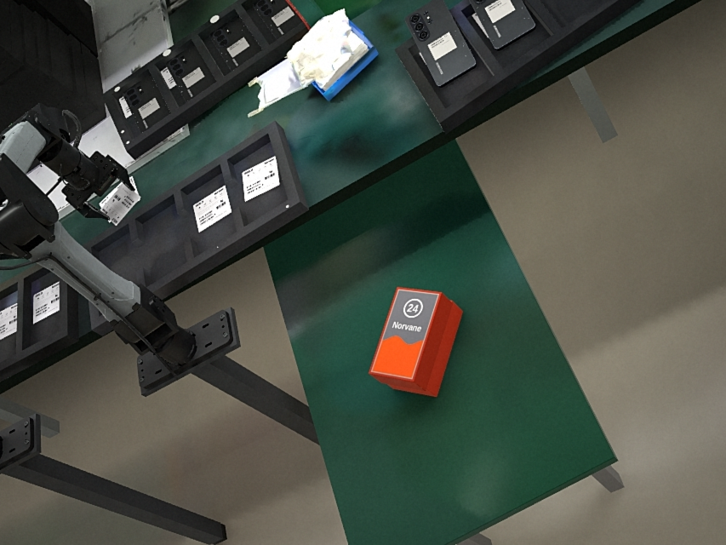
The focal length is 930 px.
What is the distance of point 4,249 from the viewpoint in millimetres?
1399

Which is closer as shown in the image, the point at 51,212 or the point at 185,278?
the point at 51,212

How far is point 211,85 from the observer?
1.914 meters

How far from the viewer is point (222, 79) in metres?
1.910

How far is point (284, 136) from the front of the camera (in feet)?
5.840

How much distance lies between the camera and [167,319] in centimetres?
155.4

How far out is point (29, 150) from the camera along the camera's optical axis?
1.511 m

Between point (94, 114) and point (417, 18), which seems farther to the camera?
point (94, 114)

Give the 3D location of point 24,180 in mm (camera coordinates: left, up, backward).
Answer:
(508, 138, -1393)

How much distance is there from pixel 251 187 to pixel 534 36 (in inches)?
23.03

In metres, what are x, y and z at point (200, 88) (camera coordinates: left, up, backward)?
(0.340, 0.384, -1.943)

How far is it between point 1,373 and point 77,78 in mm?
668

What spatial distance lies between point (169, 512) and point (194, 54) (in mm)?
1038

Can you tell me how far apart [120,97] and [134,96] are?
55 mm

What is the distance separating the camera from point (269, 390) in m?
1.816

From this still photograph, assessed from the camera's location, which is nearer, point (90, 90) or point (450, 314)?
point (450, 314)

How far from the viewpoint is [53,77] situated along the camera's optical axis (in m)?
1.983
